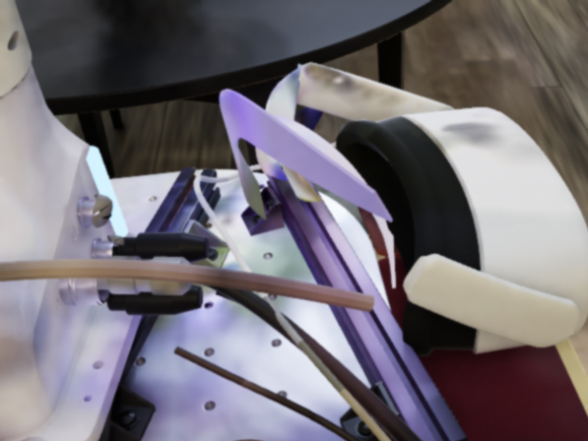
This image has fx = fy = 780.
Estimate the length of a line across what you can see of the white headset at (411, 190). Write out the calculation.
Physical span ≈ 25.0 cm
Edge pixels: (283, 77), (574, 334)
Span in pixels = √((574 - 283)² + (334 - 77)²) = 388 px
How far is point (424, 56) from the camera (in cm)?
233.0
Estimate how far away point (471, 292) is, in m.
0.403
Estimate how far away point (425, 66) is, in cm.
228.3
